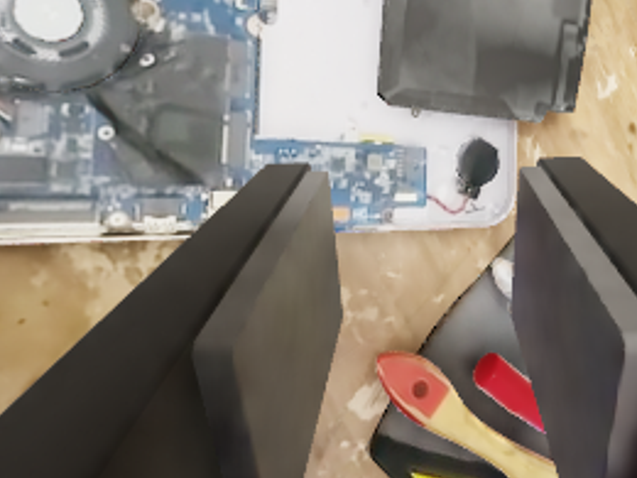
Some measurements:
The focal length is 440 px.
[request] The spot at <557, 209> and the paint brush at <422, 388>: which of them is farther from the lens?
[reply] the paint brush at <422, 388>
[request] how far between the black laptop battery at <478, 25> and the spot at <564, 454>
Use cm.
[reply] 18.4cm
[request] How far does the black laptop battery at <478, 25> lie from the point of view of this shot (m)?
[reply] 0.177m
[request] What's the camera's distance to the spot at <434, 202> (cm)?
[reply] 19.5cm
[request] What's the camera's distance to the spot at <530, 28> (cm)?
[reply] 17.8cm
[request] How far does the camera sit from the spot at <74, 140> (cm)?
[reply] 17.3cm
